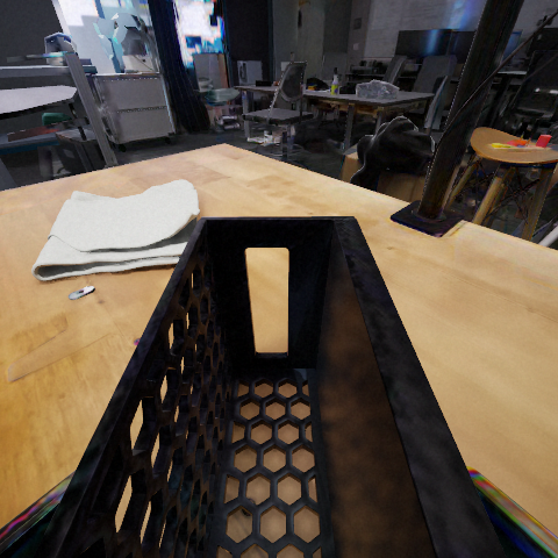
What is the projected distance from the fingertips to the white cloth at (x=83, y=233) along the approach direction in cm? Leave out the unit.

25.8

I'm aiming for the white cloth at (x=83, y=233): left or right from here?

left

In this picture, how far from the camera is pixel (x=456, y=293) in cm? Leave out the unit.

29.8

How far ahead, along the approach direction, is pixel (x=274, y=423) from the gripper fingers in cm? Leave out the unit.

11.0

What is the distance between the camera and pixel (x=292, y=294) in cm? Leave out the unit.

17.1

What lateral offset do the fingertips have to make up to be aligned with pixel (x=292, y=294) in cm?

0.7 to the right

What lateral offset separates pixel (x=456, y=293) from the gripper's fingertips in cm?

18.4 to the right

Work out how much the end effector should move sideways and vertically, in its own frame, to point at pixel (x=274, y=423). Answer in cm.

0.4 to the left, 2.8 down

